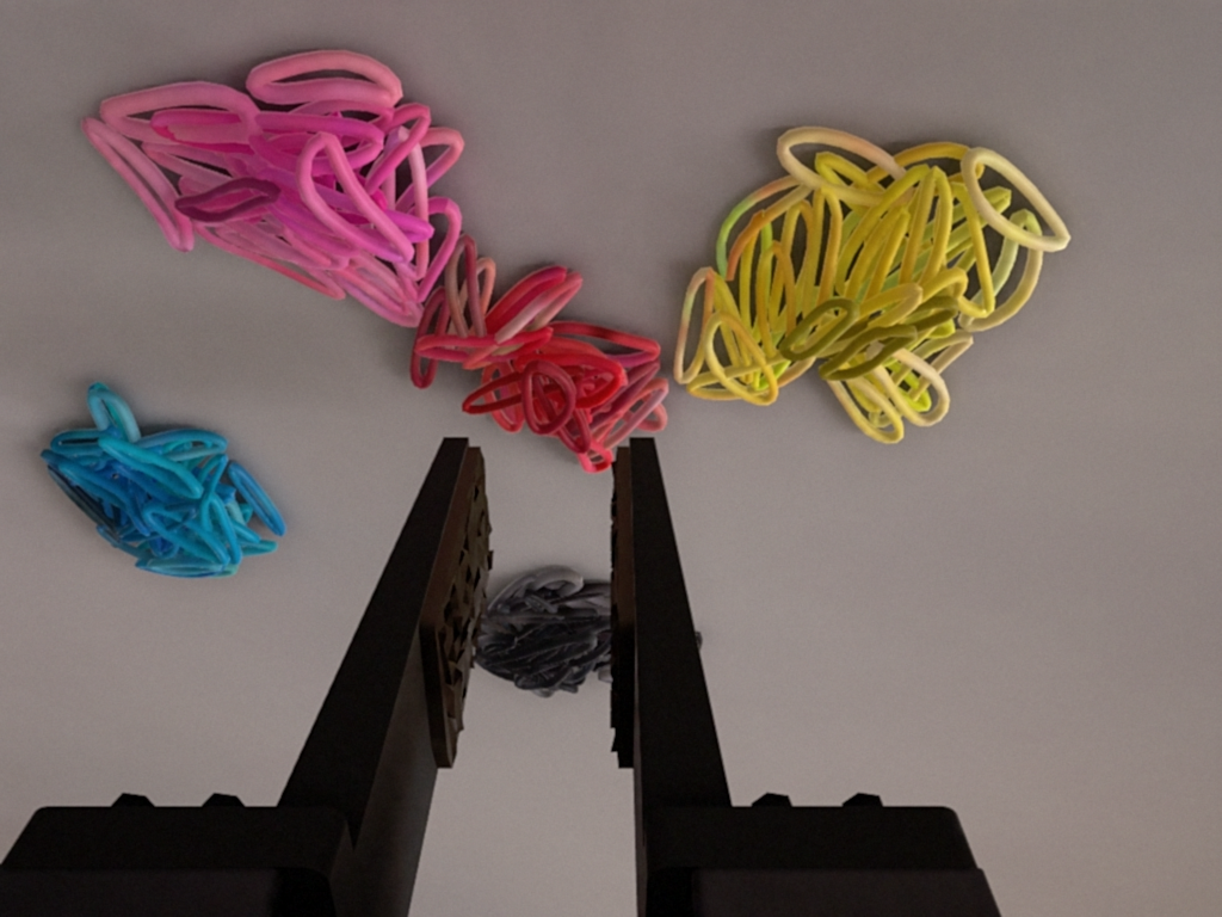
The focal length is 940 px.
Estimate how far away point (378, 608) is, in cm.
11.2
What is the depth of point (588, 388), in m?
0.18
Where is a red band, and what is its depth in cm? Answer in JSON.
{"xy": [568, 406], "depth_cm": 17.9}
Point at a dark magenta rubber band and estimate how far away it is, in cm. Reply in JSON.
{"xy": [184, 201], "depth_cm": 15.8}
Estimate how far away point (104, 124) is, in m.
0.15
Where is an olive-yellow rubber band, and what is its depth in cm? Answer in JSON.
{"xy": [852, 318], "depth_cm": 15.3}
